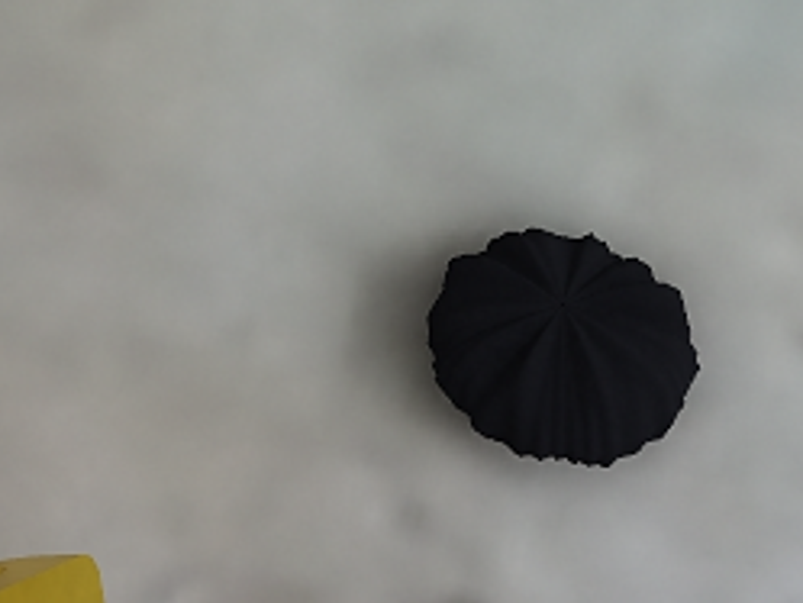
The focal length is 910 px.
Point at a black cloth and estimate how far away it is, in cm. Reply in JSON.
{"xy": [543, 324], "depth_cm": 18.9}
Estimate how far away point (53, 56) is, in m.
0.209
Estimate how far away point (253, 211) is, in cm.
20.8
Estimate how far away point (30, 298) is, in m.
0.208
